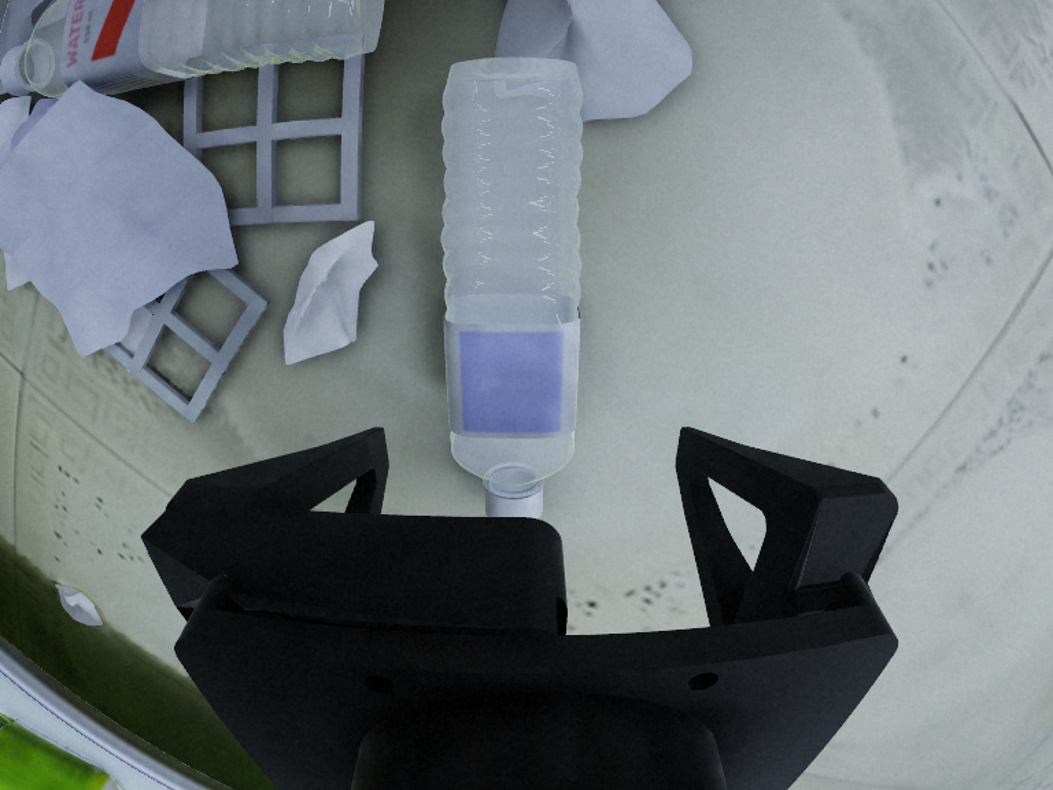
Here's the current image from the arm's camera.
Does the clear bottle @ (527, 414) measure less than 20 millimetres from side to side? Nope.
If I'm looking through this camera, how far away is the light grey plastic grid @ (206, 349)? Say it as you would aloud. Two hundred forty-two millimetres.
